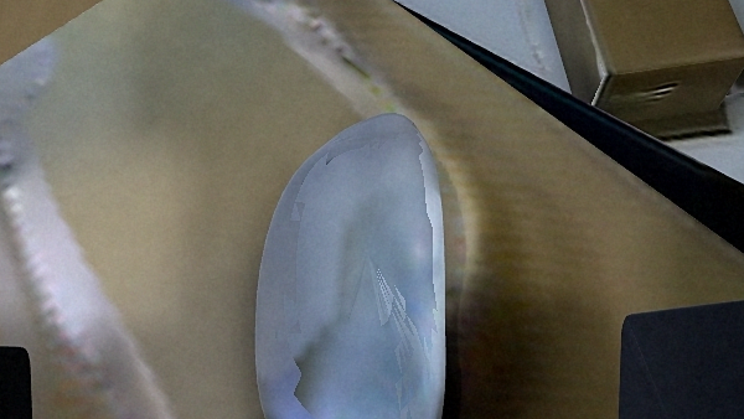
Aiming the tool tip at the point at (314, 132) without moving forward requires 3 millimeters to the left and 17 millimeters up.
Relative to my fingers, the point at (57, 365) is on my left.
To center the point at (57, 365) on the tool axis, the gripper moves 41 millimeters to the left and 15 millimeters down.
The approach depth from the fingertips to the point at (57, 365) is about 46 millimeters.
